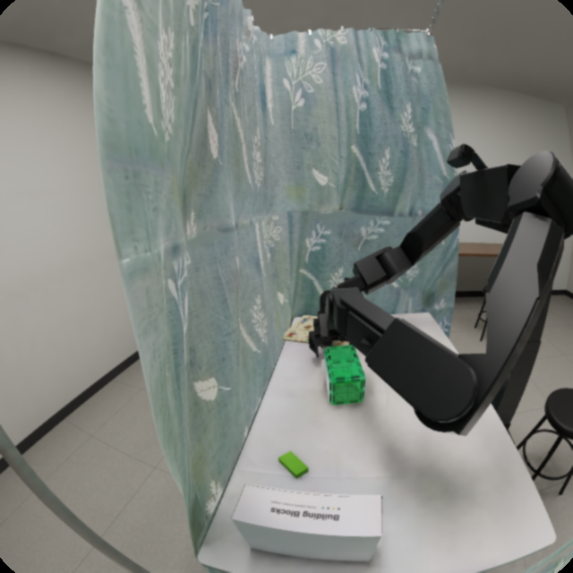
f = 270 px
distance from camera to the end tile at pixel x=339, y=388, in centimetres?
Somewhere near 59.7 centimeters.

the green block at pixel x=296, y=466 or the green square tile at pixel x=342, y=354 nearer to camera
The green block, I think.

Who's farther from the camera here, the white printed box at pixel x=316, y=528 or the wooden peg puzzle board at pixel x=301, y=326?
The wooden peg puzzle board is further away.

